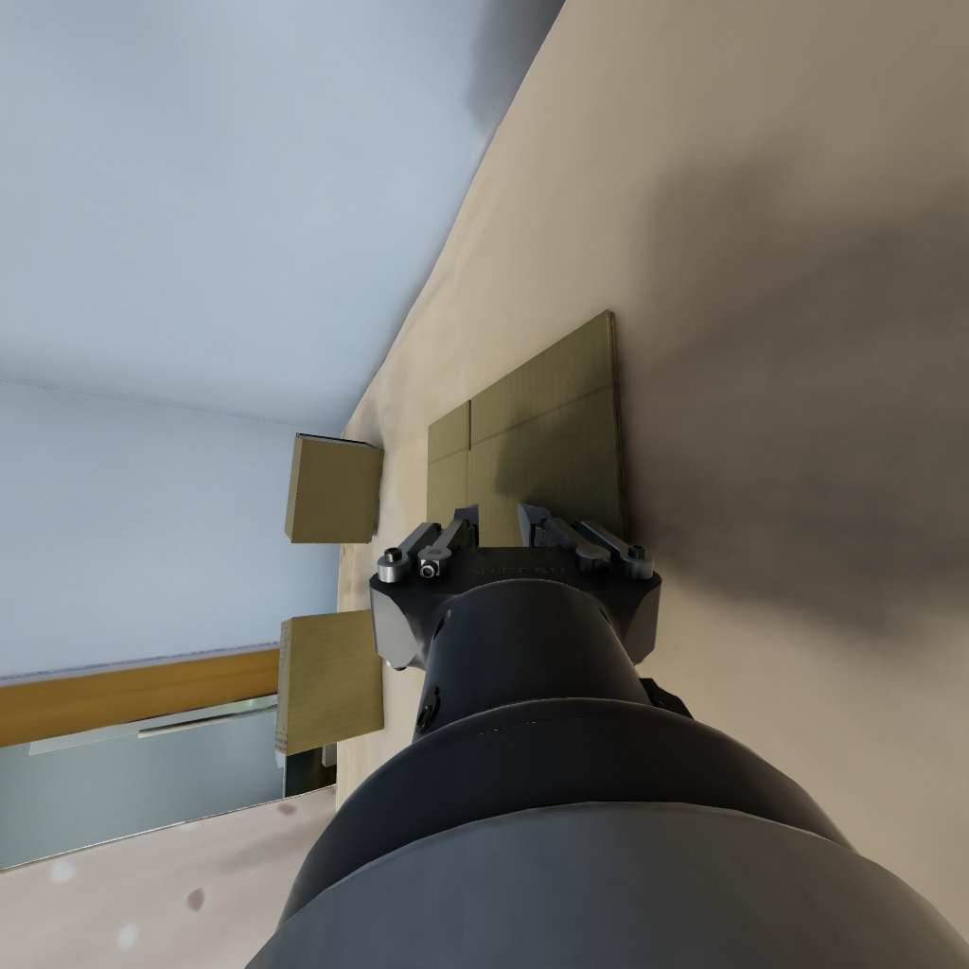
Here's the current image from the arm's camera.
<question>Find: distance between gripper tips and point column 340, row 709.</question>
<answer>Distance is 32.5 centimeters.</answer>
<question>wrist cam: point column 504, row 401 above or below the jaws' center line, how far</question>
<answer>Should be 6.5 centimeters up.</answer>
<question>I'm teleoperating. How do I nudge the gripper in its own frame to get to point column 449, row 458?</question>
<answer>Roughly 3.8 centimeters to the left, 1.7 centimeters up and 9.3 centimeters forward.</answer>
<question>Distance from the jaw tips to point column 504, row 401 along the approach axis?</question>
<answer>3.8 centimeters.</answer>
<question>Sideways move to line up with point column 504, row 401, please.</question>
<answer>For point column 504, row 401: 0.6 centimeters to the right.</answer>
